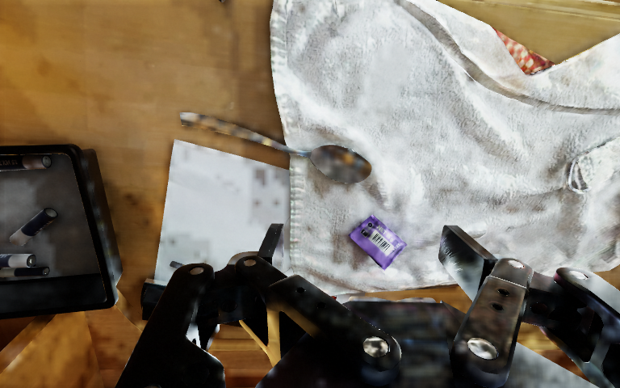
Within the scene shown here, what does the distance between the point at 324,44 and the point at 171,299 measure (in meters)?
0.259

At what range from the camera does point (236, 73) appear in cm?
28.3

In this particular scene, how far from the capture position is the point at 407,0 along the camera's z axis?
0.258 meters

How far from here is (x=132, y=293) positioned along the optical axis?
0.378 m

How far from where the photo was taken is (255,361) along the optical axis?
418 millimetres

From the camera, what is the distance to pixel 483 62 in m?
0.281

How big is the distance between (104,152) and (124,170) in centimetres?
2.6

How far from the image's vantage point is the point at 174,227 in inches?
13.48

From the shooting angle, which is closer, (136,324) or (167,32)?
(167,32)

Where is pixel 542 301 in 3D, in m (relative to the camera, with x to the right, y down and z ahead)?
(0.085, 0.039, 0.104)

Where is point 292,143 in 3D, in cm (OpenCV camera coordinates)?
(-1.9, -5.4, 30.4)

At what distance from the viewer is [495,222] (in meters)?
0.365

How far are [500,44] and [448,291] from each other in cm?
32.1

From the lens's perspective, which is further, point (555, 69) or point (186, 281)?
point (555, 69)

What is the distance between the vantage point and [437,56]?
0.288m

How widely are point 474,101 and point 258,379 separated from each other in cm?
47.3

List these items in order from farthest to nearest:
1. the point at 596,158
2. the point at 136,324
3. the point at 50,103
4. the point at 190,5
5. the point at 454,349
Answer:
the point at 136,324, the point at 596,158, the point at 50,103, the point at 190,5, the point at 454,349
